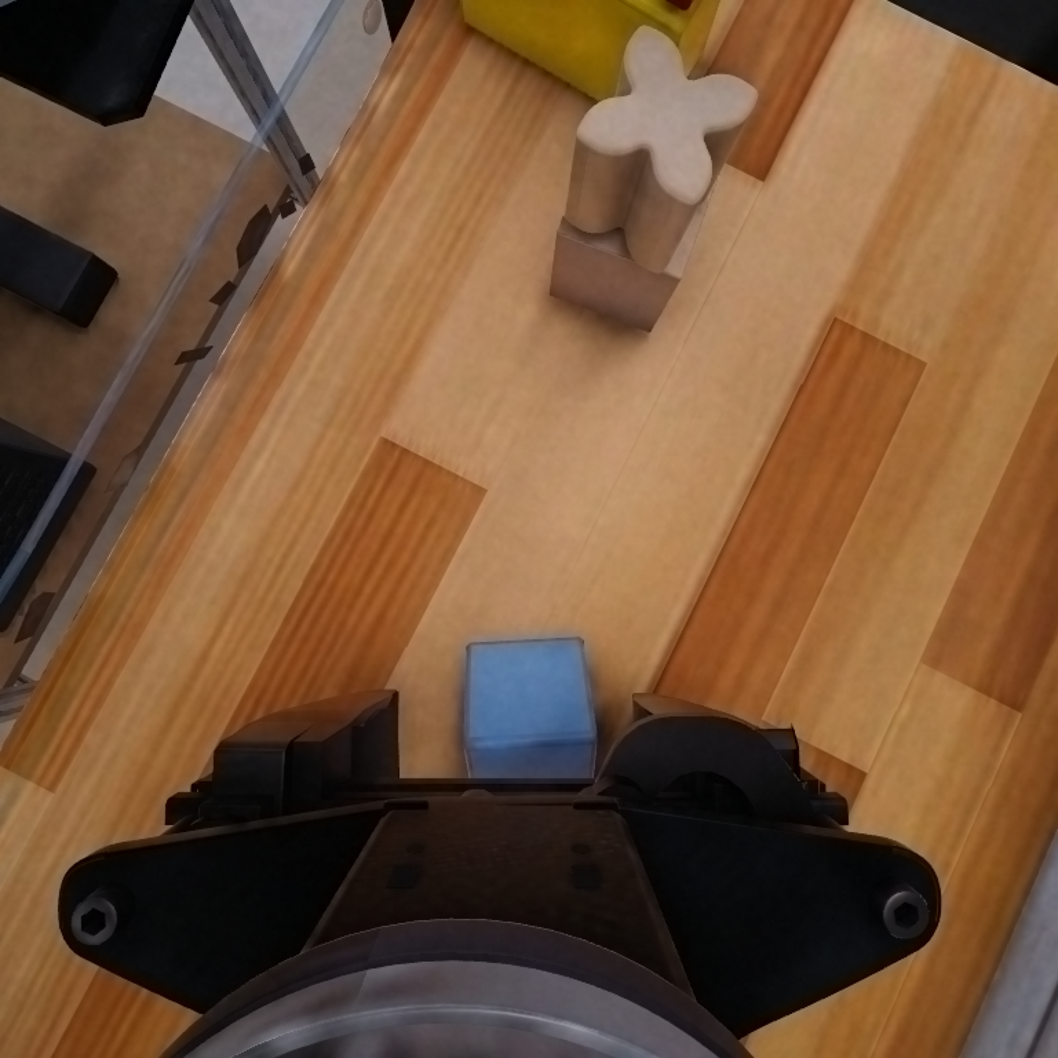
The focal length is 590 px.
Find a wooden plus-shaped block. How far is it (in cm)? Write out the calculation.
Position in the image: (668, 138)
Edges: (587, 112), (713, 184)
Span in pixels = sqrt((713 - 587)^2 + (184 - 112)^2) = 145 px
Actual span ≈ 2.5 cm
Depth = focal length * actual span / span in pixels = 590 * 2.5 / 145 = 10.2 cm
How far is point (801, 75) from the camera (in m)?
0.16
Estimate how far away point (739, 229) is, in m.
0.16
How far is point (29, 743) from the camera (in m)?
0.15
